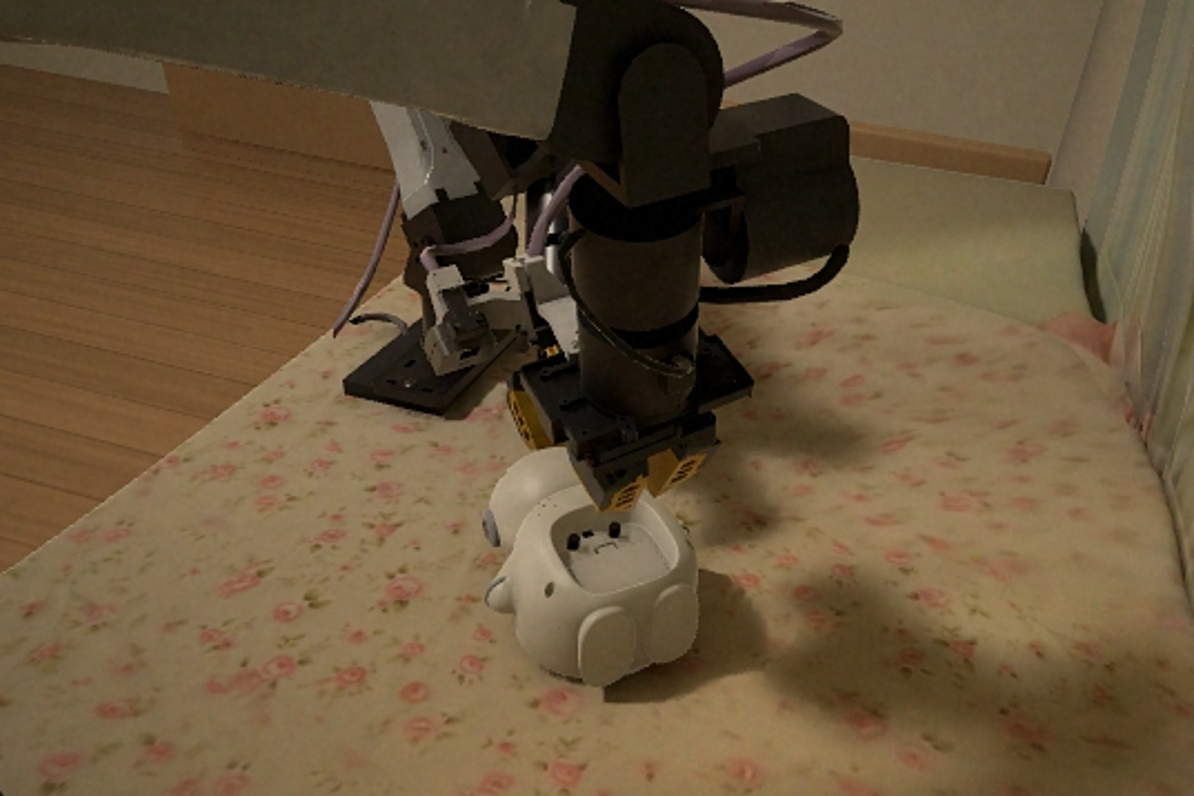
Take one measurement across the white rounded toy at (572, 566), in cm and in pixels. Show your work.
Actual size ≈ 16.6 cm
Edge pixels: (482, 518), (695, 633)
Size in pixels = √((695 − 482)² + (633 − 518)²) = 242 px
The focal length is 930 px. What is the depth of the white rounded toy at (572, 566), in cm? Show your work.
Depth = focal length × actual size ÷ size in pixels = 930 × 16.6 ÷ 242 = 63.8 cm
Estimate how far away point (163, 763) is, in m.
0.516
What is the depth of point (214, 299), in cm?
201.2
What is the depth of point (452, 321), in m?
0.628
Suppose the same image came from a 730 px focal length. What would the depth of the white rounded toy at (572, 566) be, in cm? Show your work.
Depth = focal length × actual size ÷ size in pixels = 730 × 16.6 ÷ 242 = 50.1 cm
